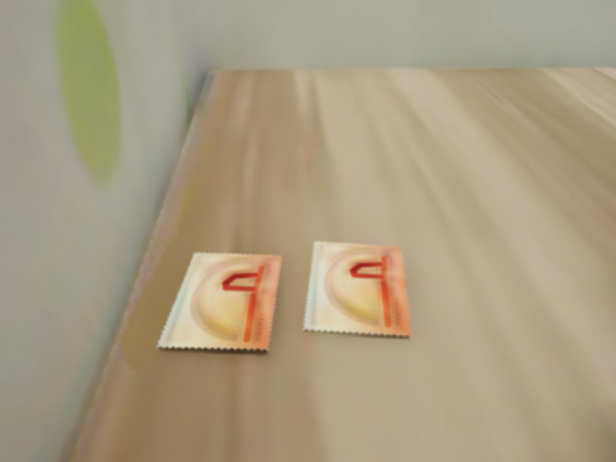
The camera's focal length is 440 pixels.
Query: Okay, pixel column 509, row 93 versus pixel column 240, row 312: which one's closer to the camera?
Result: pixel column 240, row 312
Query: What distance is pixel column 523, row 278 from the camera at? Use centimetres.
Result: roughly 14.6 cm
Query: Estimate how far from the lens pixel column 498, row 260 is. Use centimetres.
Result: roughly 15.4 cm
Query: Need depth of pixel column 270, row 102 from the camera. Use centimetres.
Result: roughly 27.4 cm
Query: What is the distance between the camera and pixel column 134, row 364? Use centimetres.
Result: roughly 11.8 cm
